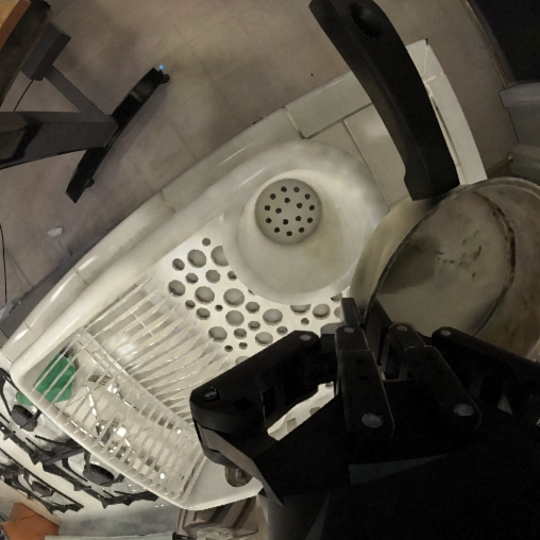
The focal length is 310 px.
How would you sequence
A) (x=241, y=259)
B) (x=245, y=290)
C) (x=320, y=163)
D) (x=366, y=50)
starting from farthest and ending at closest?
(x=245, y=290) → (x=241, y=259) → (x=320, y=163) → (x=366, y=50)

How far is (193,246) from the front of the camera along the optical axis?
0.318m

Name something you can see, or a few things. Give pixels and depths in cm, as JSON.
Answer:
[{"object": "white dish rack", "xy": [332, 263], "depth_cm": 25.6}, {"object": "small metal pan", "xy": [493, 274], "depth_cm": 19.4}]

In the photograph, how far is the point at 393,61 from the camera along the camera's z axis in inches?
3.82

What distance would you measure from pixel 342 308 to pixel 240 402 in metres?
0.083

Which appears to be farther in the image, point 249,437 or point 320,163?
point 320,163

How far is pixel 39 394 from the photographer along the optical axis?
0.929 ft

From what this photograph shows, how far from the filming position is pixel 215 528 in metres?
0.376

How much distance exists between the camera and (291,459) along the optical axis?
0.210 ft

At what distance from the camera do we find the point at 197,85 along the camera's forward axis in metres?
1.030

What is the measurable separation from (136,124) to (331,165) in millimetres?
1180

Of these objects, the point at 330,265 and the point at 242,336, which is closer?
the point at 330,265

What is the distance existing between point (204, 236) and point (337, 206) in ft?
0.460

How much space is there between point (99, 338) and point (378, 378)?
1.324 ft

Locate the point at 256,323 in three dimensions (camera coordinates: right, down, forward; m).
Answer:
(-0.017, 0.066, 0.373)

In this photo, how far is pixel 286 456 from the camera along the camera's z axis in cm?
6.5

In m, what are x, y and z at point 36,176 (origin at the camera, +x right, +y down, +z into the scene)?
(-1.118, -0.426, 1.115)

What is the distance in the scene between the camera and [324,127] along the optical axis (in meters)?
0.289
